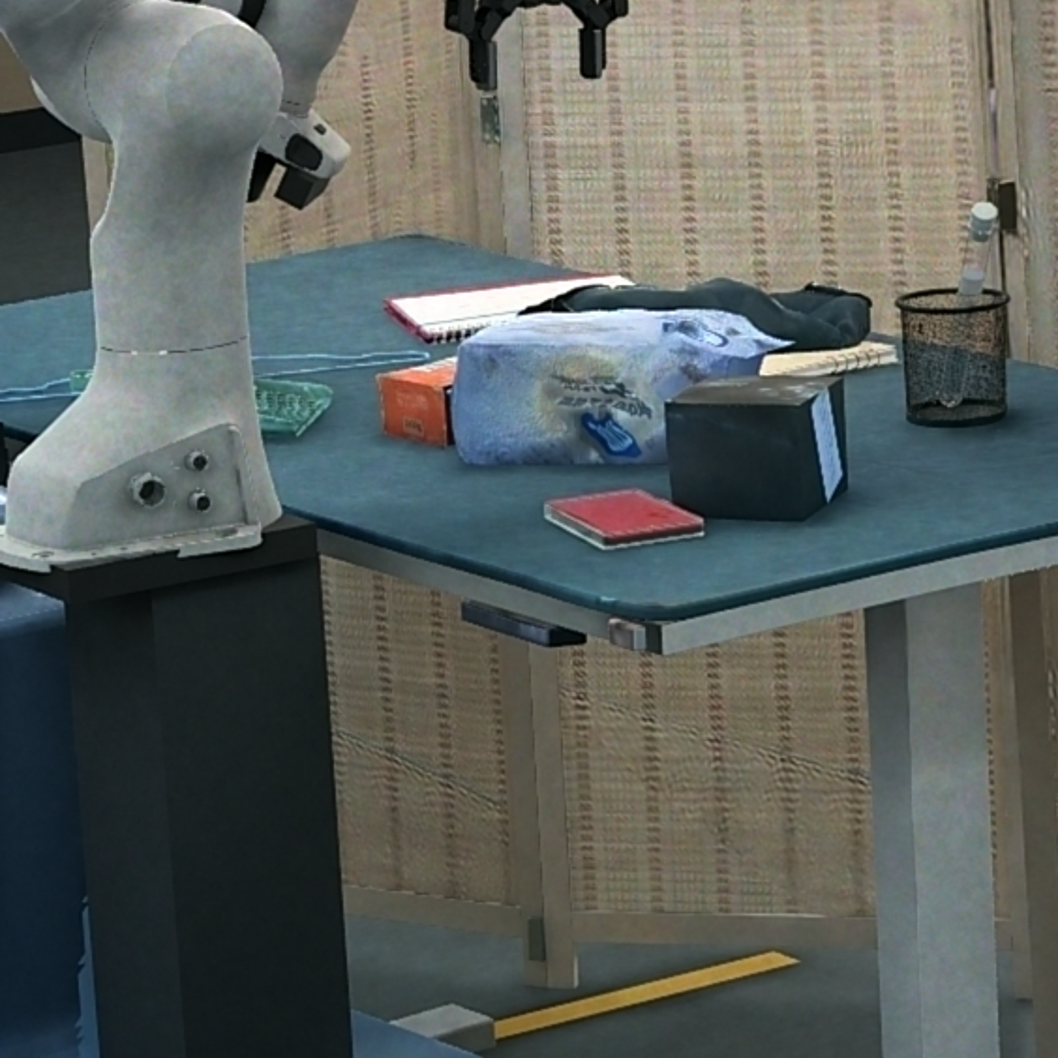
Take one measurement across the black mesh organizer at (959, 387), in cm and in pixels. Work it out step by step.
Physical size ~ 7.9 cm
Edge pixels: (904, 357), (1005, 357)
Apparent size = 1005 - 904 = 101 px
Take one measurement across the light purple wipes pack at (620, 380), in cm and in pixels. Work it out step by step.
Physical size ~ 12.4 cm
Edge pixels: (620, 309), (620, 464)
Apparent size = 464 - 309 = 155 px
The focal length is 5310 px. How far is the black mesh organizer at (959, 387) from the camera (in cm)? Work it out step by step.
Distance from the camera = focal length * physical size / apparent size = 5310 * 7.9 / 101 = 415.3 cm
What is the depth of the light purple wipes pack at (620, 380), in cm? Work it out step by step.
Distance from the camera = focal length * physical size / apparent size = 5310 * 12.4 / 155 = 424.8 cm
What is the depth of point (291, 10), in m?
4.196
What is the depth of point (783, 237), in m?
5.027
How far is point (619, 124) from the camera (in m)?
5.033
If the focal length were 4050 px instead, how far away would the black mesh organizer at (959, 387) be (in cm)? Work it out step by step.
Distance from the camera = focal length * physical size / apparent size = 4050 * 7.9 / 101 = 316.8 cm
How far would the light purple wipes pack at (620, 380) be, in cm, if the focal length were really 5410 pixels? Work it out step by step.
Distance from the camera = focal length * physical size / apparent size = 5410 * 12.4 / 155 = 432.8 cm
